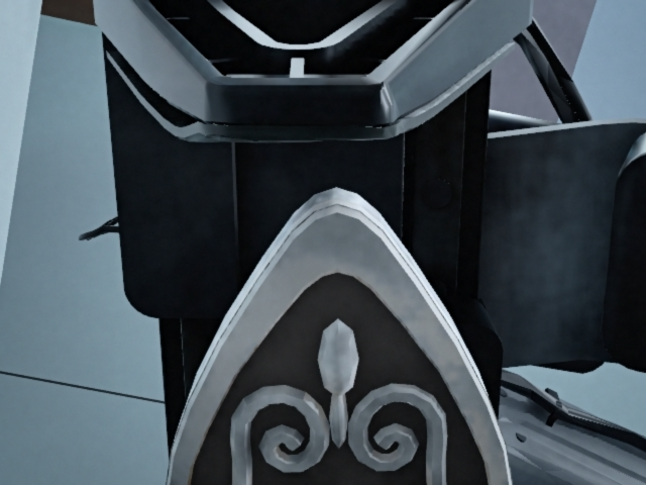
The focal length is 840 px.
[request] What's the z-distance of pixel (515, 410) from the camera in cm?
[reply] 29 cm
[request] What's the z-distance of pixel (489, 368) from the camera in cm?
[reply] 15 cm
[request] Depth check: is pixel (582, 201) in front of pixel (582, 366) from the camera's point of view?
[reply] Yes
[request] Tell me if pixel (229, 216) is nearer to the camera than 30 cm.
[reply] Yes
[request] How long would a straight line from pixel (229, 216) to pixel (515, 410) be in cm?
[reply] 18 cm
